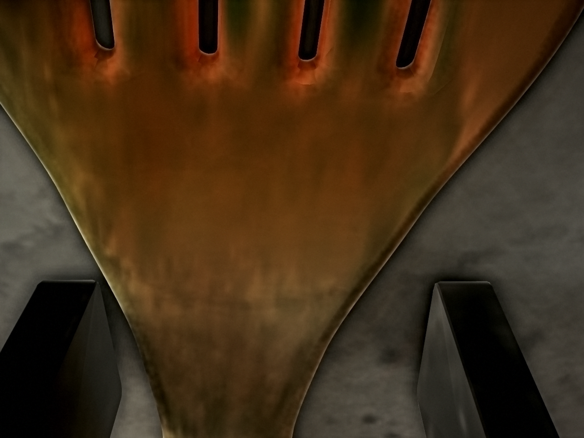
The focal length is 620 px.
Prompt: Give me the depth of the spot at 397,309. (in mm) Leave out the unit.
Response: 84

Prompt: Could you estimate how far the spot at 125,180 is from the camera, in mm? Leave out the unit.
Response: 62

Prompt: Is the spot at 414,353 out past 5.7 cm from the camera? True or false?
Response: true

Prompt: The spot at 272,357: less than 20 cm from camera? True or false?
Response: true

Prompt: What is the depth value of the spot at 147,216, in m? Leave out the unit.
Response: 0.064

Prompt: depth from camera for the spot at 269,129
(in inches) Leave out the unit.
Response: 2.4

